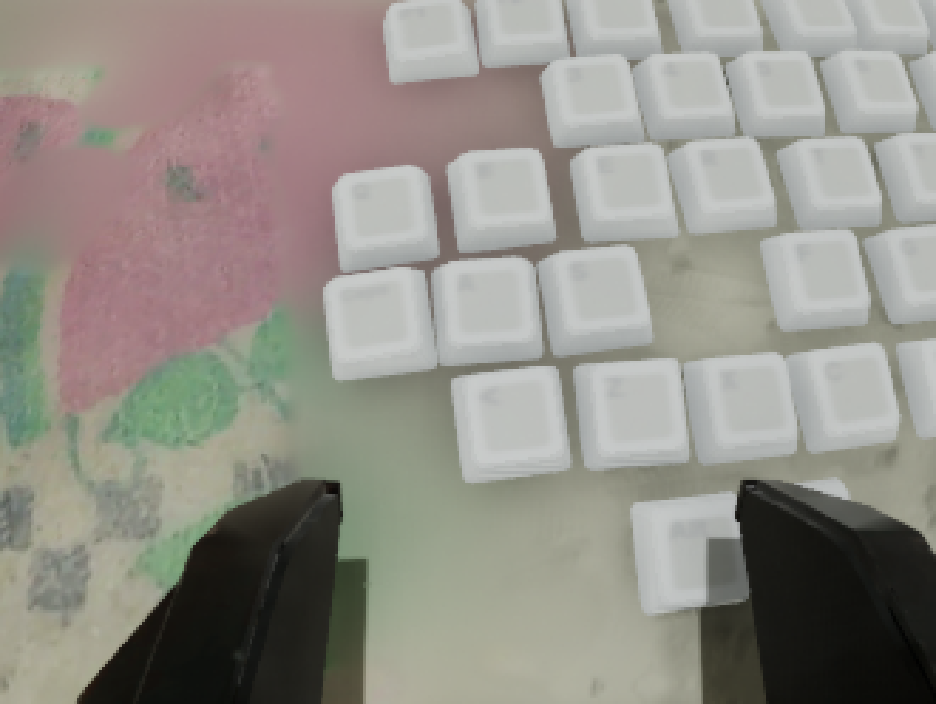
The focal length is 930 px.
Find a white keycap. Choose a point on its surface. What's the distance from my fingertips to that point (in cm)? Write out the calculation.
Where the fingertips would meet: at (552, 497), depth: about 10.8 cm
White keycap: at (398, 308), depth: about 13.5 cm
Forward = object depth - fingertip depth = 13.5 - 10.8 = 2.7 cm
Right of the fingertips: about -2.0 cm
Down from the fingertips: about -2.5 cm
Straight-line distance = sqrt(forward^2 + right^2 + down^2) = sqrt(2.7^2 + (-2.0)^2 + (-2.5)^2) = 4.2 cm
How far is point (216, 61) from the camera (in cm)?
16.0
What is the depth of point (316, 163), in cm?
15.2
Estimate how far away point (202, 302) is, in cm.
14.4
